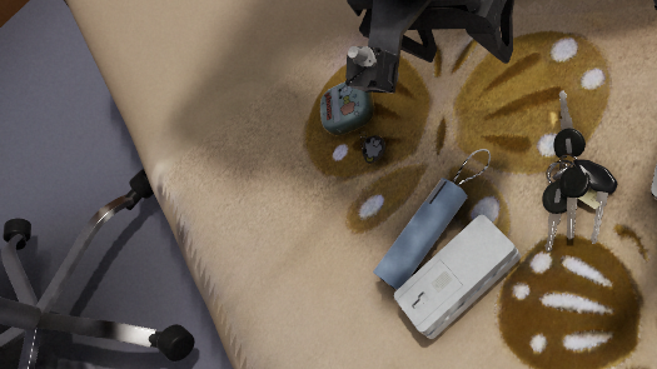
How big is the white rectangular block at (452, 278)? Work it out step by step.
Actual size ~ 10.8 cm
Edges: (410, 318), (502, 234)
Size in the image = sqrt((502 - 410)**2 + (318 - 234)**2) = 125 px
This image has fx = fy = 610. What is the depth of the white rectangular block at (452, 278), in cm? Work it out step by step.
Depth = focal length * actual size / size in the image = 610 * 10.8 / 125 = 52.7 cm
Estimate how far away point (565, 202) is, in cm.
53.0
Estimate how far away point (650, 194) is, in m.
0.500
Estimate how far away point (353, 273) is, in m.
0.594
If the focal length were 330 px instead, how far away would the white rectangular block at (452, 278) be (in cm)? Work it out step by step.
Depth = focal length * actual size / size in the image = 330 * 10.8 / 125 = 28.5 cm
